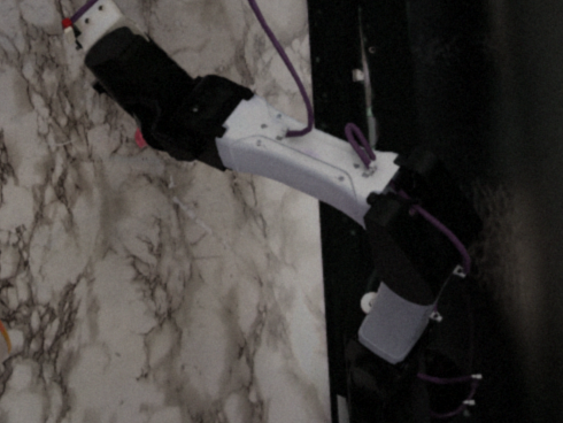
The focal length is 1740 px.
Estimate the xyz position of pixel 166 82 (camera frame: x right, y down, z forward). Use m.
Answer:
(-0.113, -0.127, 1.705)

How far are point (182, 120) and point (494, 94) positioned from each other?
611 millimetres

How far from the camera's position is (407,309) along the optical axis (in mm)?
1725

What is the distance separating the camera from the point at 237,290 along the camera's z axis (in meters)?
2.014

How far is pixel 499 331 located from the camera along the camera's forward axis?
205.1 cm

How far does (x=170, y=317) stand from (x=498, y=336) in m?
0.385

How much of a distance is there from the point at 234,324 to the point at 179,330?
0.065 m

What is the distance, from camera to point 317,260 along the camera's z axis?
2.045m

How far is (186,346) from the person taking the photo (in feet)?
6.494

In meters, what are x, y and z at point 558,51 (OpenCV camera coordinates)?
(0.347, -0.201, 2.201)

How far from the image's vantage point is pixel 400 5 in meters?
2.185

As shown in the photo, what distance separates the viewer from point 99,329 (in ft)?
6.457

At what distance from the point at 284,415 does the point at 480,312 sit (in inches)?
10.62

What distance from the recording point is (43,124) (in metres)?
2.045

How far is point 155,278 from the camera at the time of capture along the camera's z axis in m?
2.002

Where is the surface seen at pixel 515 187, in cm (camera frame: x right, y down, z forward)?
(28.2, -2.9, 212.2)
